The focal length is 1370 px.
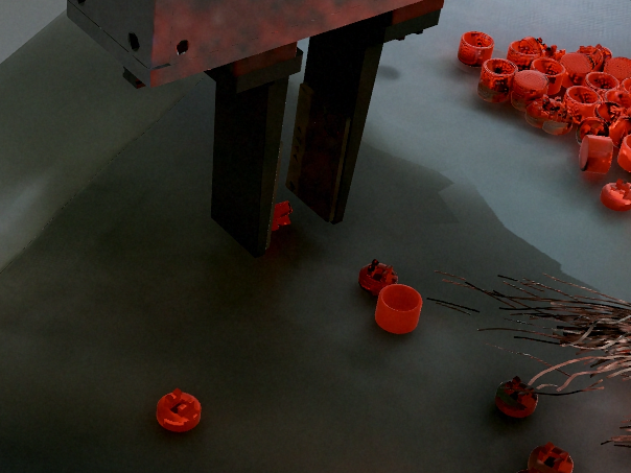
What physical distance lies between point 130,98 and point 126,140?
28mm

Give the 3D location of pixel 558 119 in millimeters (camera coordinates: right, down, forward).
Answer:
(99, -48, 557)

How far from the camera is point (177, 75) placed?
1.229 ft

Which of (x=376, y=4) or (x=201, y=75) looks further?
(x=201, y=75)

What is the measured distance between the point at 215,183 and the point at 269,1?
9.8cm

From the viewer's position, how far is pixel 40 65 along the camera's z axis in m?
0.55

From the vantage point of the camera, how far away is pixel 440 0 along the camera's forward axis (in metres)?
0.44

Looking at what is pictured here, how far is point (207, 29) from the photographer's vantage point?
372 millimetres

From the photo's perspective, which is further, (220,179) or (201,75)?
(201,75)

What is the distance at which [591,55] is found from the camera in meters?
0.59

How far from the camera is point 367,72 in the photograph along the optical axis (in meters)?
0.45

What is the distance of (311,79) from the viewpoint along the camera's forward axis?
46.4 centimetres

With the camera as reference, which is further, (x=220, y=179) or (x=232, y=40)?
(x=220, y=179)

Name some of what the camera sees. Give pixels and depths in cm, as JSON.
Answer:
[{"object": "hollow red cylinder", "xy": [397, 311], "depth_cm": 44.5}, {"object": "red shell", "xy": [544, 65], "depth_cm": 58.2}]

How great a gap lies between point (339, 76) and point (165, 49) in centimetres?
9.8

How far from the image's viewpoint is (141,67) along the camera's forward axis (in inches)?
14.57

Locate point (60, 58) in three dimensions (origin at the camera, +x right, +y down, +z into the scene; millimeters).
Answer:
(-103, -72, 553)

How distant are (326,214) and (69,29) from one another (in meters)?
0.16
